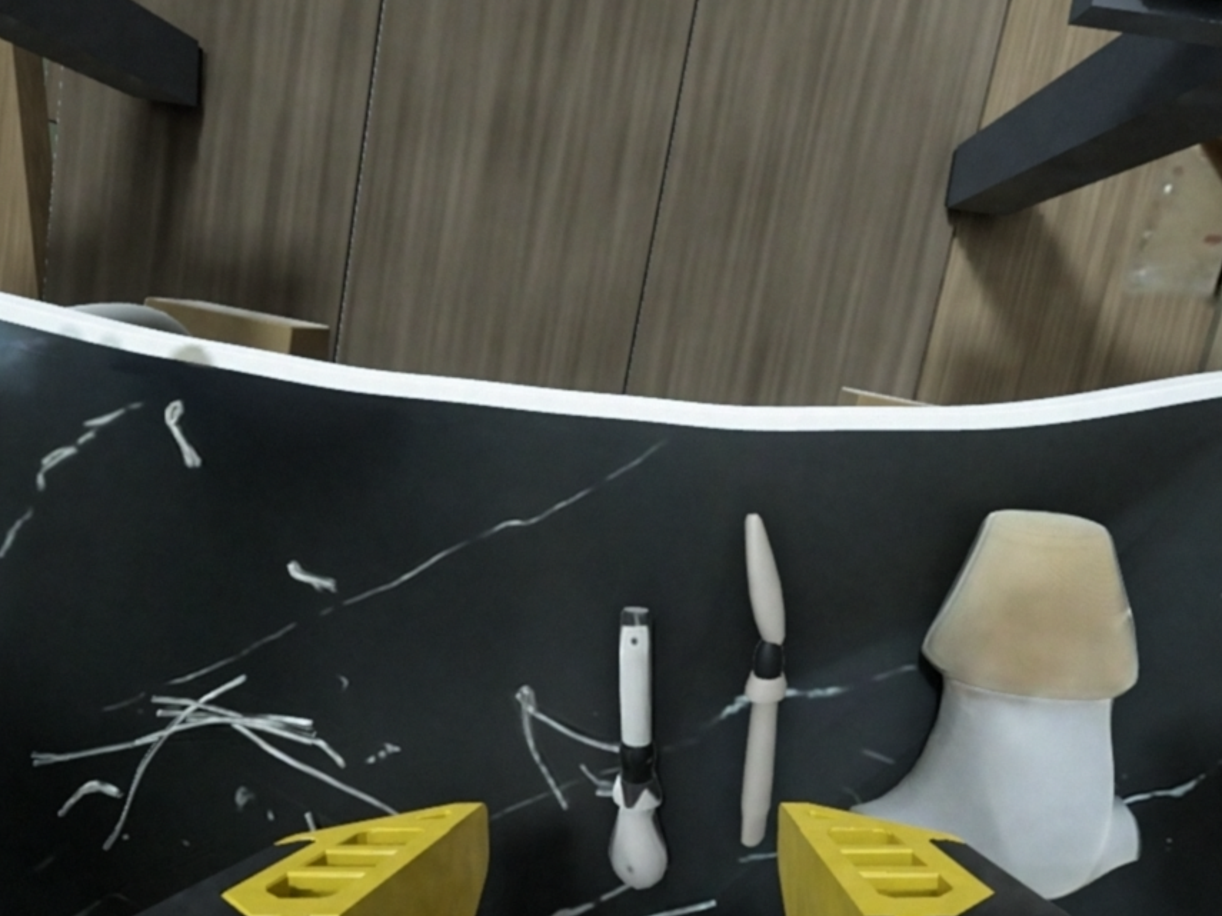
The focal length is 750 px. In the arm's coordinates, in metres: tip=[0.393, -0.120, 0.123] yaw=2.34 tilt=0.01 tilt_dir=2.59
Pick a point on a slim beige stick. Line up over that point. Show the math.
Slim beige stick: pixel (761, 679)
Where the gripper would land: (645, 690)
Error right in the image ~ 0.032 m
Error up in the image ~ 0.005 m
Image right, in the arm's axes = (cos(yaw), sin(yaw)) = (cos(2.34), sin(2.34)) = (-0.696, 0.718)
Image up, in the arm's axes = (-sin(yaw), cos(yaw)) = (-0.718, -0.696)
Move = error right * image right + error up * image up = 0.032 * (-0.696, 0.718) + 0.005 * (-0.718, -0.696) = (-0.026, 0.019) m
Target = tip + move = (0.393, -0.120) + (-0.026, 0.019) = (0.367, -0.101) m
Length of the move = sqrt((-0.026)**2 + 0.019**2) = 0.032 m
Lined up to begin with (within 0.02 m)? 0.032 >= 0.02, so no
